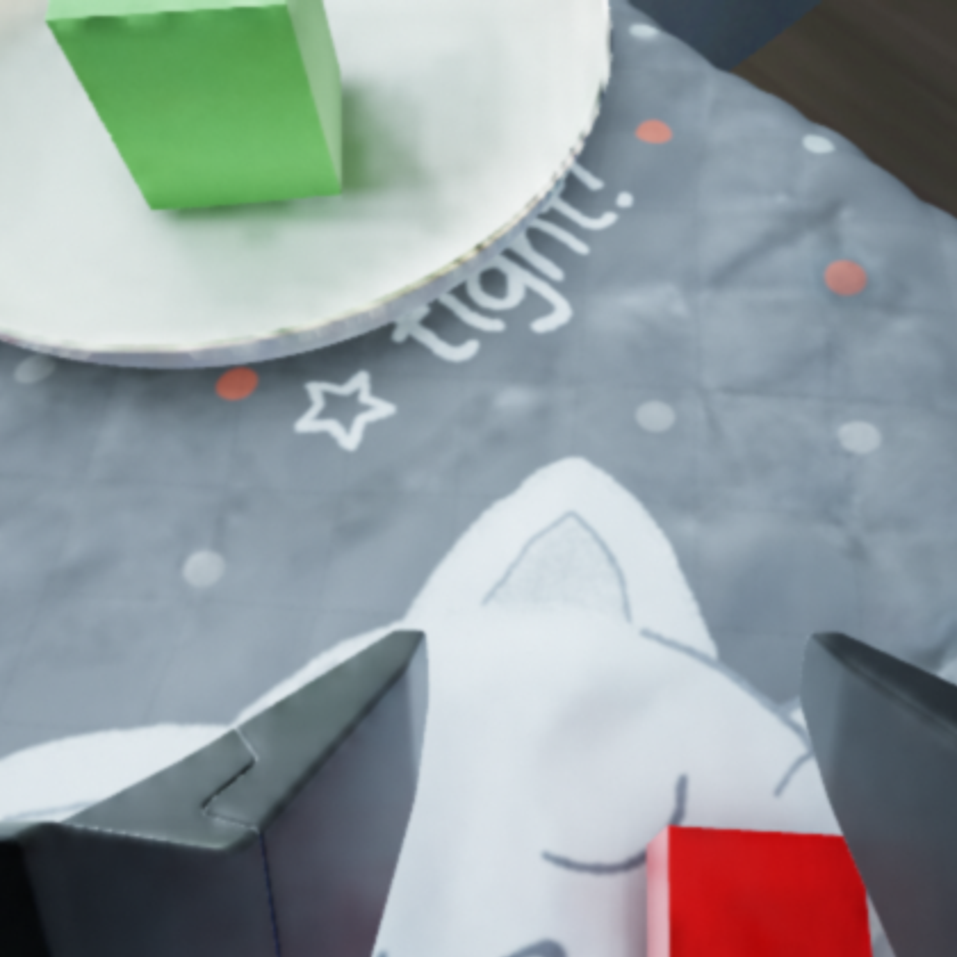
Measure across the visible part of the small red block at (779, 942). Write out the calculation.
True size ≈ 3.5 cm
Opposite edges: (647, 942), (870, 942)
Size in the image = 870 − 647 = 223 px
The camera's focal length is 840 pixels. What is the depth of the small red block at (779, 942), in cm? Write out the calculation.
Distance = focal length × true size ÷ size in the image = 840 × 3.5 ÷ 223 = 13.2 cm
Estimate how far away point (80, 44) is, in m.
0.178
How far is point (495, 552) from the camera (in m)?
0.179
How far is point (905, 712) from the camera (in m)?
0.083
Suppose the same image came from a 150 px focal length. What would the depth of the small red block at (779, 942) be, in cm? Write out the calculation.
Distance = focal length × true size ÷ size in the image = 150 × 3.5 ÷ 223 = 2.4 cm
